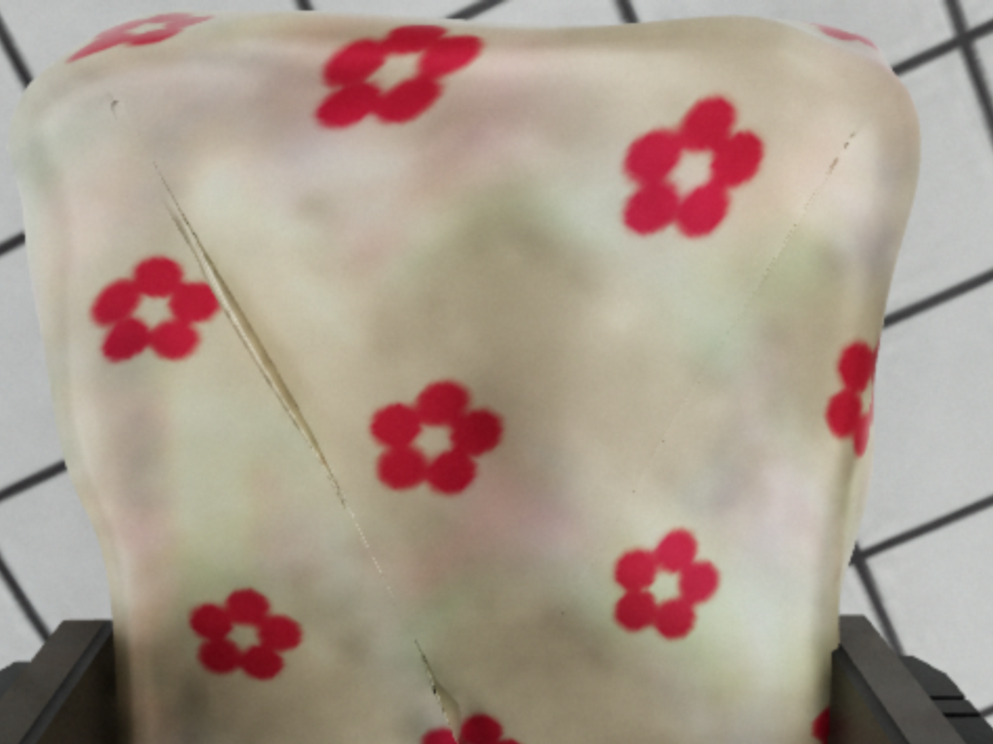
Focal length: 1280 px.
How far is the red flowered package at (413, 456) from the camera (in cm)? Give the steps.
Physical size ≈ 8.5 cm
Edge pixels: (62, 456), (873, 456)
Apparent size = 873 − 62 = 811 px
Depth = focal length × physical size / apparent size = 1280 × 8.5 / 811 = 13.4 cm
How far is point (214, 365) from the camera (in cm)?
13.2
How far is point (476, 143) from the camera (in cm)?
11.8
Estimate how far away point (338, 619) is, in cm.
13.6
